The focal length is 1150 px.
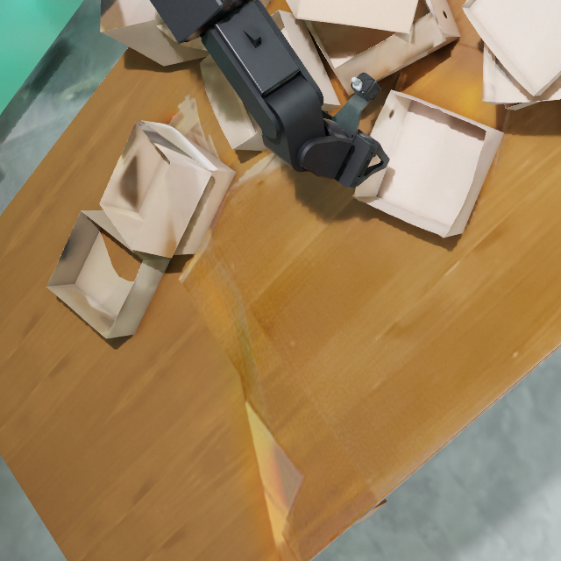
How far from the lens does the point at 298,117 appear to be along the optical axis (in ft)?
4.534

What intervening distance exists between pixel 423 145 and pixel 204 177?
1.082 ft

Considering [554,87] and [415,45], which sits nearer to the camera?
[554,87]

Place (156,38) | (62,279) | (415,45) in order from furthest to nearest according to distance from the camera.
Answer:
(62,279) > (156,38) > (415,45)

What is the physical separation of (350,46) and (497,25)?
9.35 inches

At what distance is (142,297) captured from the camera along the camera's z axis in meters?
1.852

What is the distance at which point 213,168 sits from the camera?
173.1cm

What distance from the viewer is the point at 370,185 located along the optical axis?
162.1 cm

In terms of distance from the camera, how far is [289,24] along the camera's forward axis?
164.6 centimetres

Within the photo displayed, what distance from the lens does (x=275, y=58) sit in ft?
4.512

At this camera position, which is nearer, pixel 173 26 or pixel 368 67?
pixel 173 26

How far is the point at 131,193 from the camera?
6.027 feet

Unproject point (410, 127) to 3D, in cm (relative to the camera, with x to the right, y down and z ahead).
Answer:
(18.3, -21.5, 161.4)

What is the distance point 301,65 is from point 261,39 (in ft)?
0.193

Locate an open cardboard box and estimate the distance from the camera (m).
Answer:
[444, 190], 1.592 m

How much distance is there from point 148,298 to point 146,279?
2.01 inches

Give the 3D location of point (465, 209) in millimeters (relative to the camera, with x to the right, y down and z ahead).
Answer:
(248, -96, 1536)

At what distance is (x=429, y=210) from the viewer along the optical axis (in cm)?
160.7
